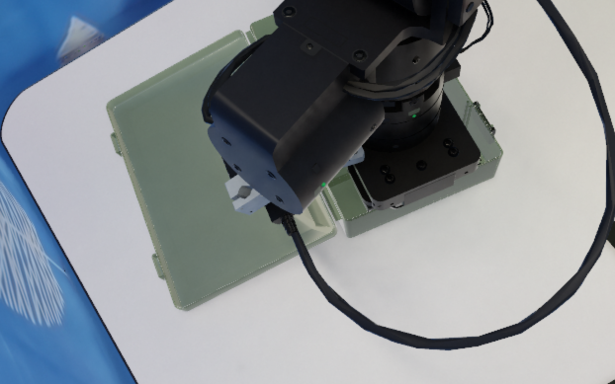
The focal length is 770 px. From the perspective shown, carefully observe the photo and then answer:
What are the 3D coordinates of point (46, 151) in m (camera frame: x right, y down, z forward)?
(-0.223, -0.035, 0.652)

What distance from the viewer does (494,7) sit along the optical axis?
2.195ft

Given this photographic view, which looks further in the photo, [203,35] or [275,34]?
[203,35]

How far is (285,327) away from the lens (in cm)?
57.1

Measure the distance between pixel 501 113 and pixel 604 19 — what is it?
125 millimetres

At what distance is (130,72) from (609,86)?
15.80 inches

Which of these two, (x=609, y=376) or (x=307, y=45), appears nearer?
(x=307, y=45)

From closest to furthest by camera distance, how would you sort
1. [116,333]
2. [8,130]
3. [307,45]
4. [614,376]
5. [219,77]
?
1. [307,45]
2. [219,77]
3. [614,376]
4. [116,333]
5. [8,130]

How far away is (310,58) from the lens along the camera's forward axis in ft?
1.034

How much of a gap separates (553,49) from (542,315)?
35.4 cm

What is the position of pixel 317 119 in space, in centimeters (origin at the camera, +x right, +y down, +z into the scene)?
(0.4, -3.0, 32.1)

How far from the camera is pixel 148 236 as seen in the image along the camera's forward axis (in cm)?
61.1

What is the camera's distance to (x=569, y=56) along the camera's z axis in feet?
2.107

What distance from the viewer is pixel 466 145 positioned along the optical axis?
0.429 metres

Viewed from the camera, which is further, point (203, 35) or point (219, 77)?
point (203, 35)

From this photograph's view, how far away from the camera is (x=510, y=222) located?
0.588 meters

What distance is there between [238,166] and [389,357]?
25.3cm

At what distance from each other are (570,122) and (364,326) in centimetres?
30.6

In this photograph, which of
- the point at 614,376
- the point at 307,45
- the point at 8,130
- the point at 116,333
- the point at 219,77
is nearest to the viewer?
the point at 307,45

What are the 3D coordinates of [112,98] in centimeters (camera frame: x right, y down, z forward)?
(-17.1, -8.2, 66.8)

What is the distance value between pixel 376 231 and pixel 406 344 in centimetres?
21.4

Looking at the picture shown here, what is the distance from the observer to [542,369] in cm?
54.3

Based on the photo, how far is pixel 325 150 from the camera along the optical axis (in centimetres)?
33.0
